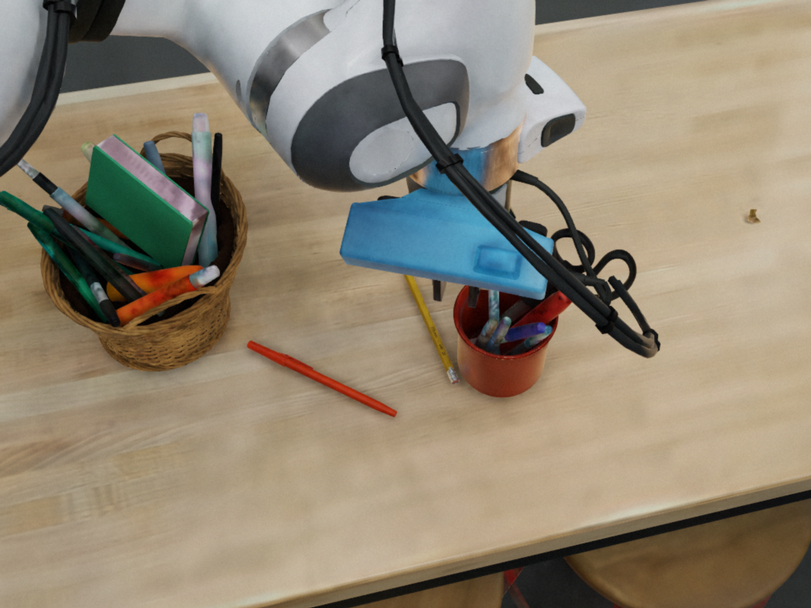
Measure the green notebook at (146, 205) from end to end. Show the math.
True size: about 10.8 cm
Endpoints: (91, 161), (198, 247)
Apparent size = sqrt((198 - 91)^2 + (247 - 161)^2) = 137 px
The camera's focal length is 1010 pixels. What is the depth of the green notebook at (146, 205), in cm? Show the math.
Distance from the camera = focal length * true size / apparent size = 1010 * 10.8 / 137 = 79.6 cm
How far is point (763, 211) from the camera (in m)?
1.032
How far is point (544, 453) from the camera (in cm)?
87.6
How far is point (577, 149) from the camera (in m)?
1.067
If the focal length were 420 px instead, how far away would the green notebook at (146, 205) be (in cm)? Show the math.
Distance from the camera = focal length * true size / apparent size = 420 * 10.8 / 137 = 33.1 cm
